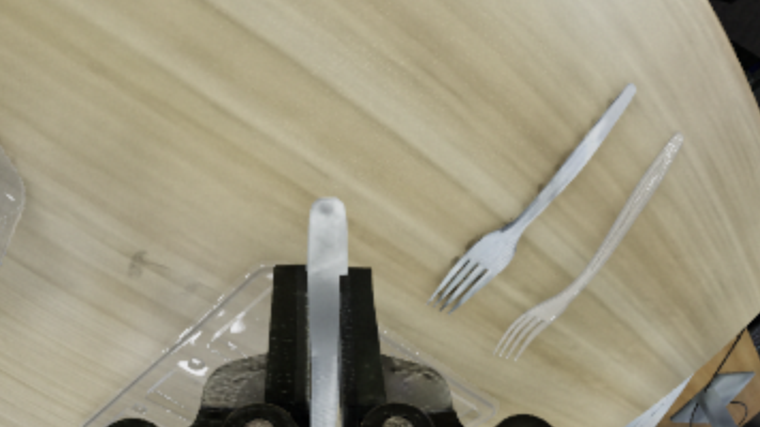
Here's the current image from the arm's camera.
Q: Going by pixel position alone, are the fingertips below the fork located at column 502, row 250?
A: yes
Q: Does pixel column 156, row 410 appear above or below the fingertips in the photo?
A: below
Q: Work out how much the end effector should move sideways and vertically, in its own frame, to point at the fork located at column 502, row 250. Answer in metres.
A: 0.098 metres right, 0.072 metres down
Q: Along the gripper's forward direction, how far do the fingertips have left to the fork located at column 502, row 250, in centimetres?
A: 10.9 centimetres
